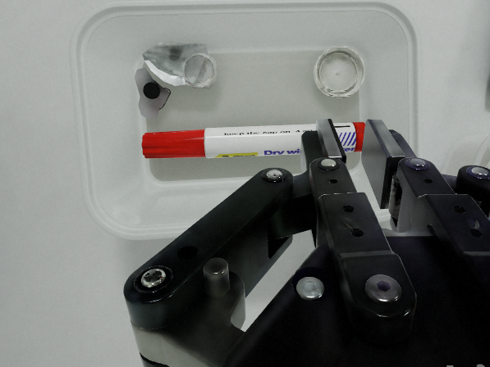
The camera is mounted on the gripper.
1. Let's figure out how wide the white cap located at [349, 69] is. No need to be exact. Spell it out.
three centimetres
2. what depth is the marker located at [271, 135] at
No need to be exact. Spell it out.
twenty-two centimetres
